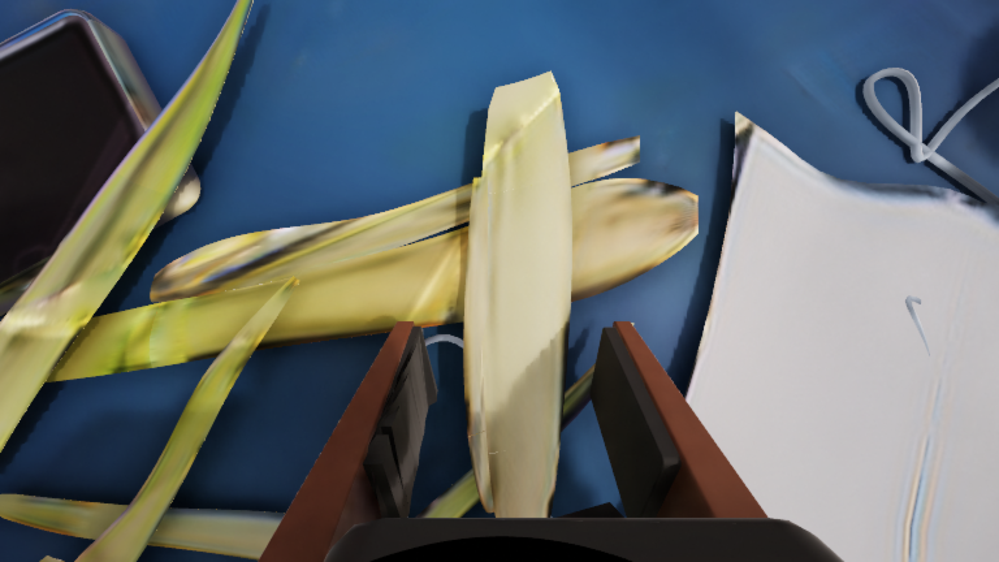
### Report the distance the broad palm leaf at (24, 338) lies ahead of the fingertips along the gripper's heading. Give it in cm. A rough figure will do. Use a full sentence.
Along the gripper's pointing direction, the broad palm leaf at (24, 338) lies ahead of the fingertips by 1cm.

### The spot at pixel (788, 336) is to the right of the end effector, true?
Yes.

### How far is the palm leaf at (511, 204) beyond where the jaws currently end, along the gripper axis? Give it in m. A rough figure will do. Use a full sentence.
Only counting the approach direction, the palm leaf at (511, 204) is forward of the fingertip plane by 0.03m.

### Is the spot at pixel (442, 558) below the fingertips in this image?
Yes.

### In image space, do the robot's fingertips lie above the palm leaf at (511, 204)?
No.

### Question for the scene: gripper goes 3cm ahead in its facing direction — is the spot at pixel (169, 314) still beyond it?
No.

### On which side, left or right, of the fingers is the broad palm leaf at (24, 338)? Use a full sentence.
With the gripper as reference, the broad palm leaf at (24, 338) sits to the left.

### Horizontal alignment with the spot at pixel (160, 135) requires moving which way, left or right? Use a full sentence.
To center on the spot at pixel (160, 135), the arm must translate left.

